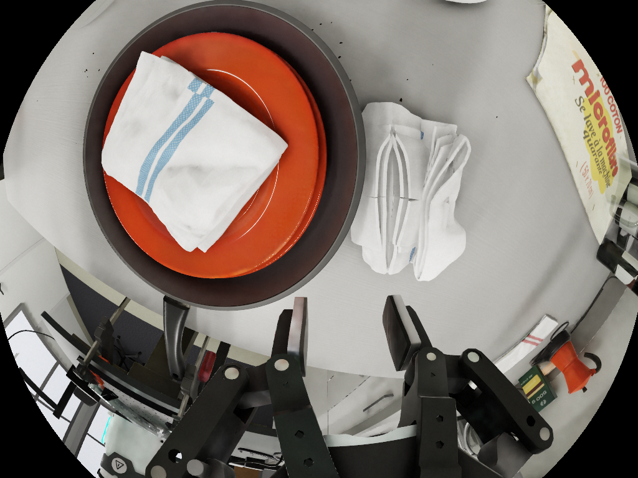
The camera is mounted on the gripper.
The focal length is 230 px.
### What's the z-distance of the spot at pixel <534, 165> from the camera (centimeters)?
Somewhere near 19.8 cm.

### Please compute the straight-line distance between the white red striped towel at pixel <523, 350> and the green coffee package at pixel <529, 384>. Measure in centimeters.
Straight line: 37.3 cm.

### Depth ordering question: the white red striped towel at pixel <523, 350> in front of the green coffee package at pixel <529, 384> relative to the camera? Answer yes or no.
Yes.

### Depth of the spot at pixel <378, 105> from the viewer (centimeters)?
Estimated at 16.6 cm.

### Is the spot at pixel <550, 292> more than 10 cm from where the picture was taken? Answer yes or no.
Yes.

